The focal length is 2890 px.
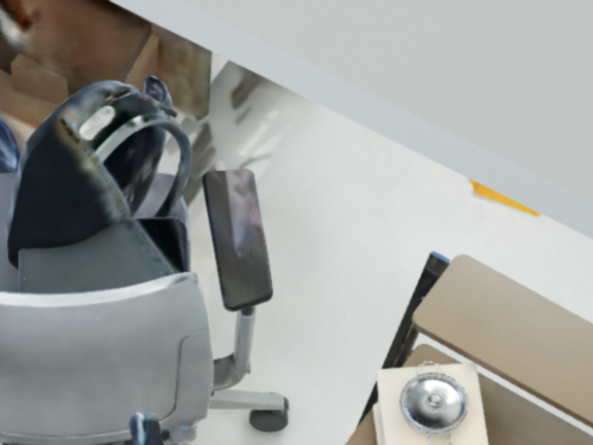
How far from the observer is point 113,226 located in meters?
4.599

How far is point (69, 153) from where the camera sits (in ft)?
14.509

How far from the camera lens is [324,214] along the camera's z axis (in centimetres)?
537.8

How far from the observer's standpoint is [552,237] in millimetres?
5369

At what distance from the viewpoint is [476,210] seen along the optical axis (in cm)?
539.6

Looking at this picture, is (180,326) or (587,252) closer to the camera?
(180,326)

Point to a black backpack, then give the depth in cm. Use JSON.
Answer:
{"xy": [69, 198], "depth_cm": 448.2}

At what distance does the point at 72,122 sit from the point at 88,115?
0.026 meters

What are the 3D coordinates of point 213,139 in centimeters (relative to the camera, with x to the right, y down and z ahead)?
(-15.6, -15.6, 546.2)

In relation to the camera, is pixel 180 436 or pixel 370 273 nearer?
pixel 180 436

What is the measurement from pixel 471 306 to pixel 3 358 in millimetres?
718

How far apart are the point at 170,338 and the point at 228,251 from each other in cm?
21.7

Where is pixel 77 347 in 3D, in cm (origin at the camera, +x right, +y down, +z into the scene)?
(-32.9, 18.8, 434.8)

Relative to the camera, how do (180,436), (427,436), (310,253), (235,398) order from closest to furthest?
(427,436), (180,436), (235,398), (310,253)

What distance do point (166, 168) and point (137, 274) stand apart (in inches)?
35.04

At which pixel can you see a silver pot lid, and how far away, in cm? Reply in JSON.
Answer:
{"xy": [420, 405], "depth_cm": 418.0}

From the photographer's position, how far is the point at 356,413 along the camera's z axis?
16.891ft

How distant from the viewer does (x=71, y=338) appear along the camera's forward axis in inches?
169.33

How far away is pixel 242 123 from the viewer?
548.5 cm
